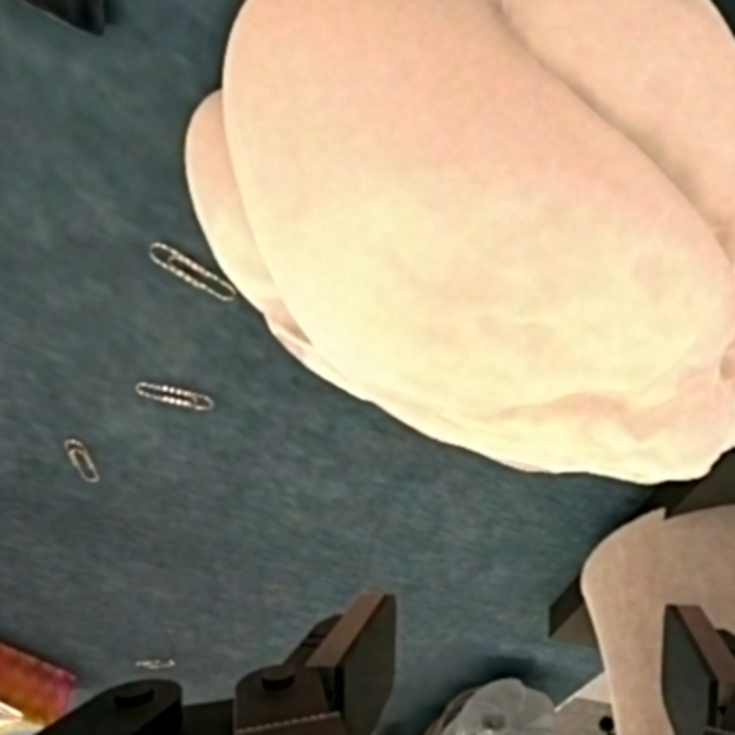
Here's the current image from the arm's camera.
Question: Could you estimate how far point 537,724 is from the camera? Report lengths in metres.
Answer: 0.390 m

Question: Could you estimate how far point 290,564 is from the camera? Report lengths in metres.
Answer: 0.365 m

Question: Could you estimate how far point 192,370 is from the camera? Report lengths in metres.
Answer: 0.274 m

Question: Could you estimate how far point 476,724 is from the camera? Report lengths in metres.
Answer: 0.385 m

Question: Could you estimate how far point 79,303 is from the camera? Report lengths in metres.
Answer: 0.261 m

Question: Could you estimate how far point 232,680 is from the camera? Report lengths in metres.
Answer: 0.493 m

